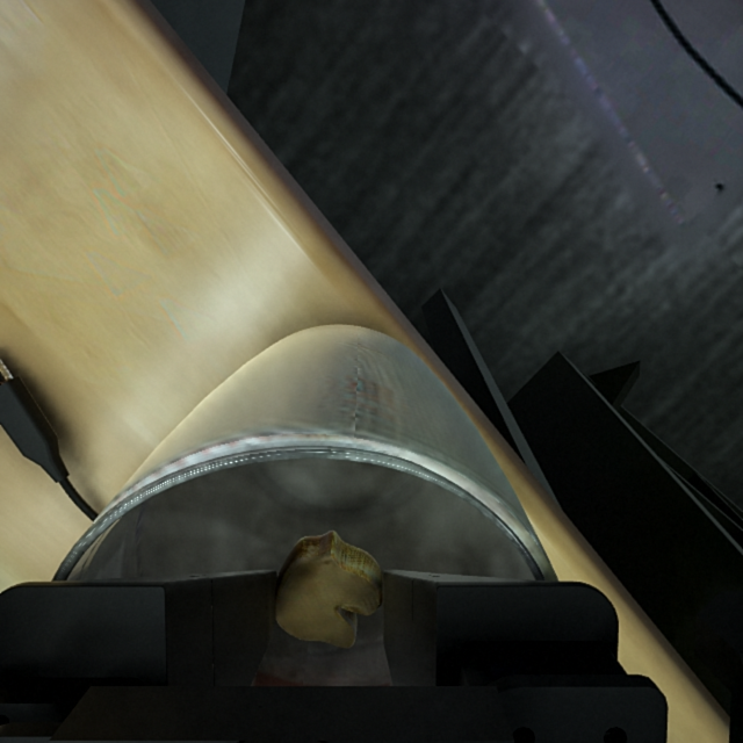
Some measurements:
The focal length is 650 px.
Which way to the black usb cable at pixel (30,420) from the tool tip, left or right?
Left
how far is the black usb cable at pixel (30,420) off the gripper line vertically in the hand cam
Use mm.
Up by 36 millimeters
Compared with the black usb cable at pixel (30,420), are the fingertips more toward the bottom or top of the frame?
Bottom
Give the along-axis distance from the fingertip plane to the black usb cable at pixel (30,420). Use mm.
54 millimeters
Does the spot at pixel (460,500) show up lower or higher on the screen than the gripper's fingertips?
Higher
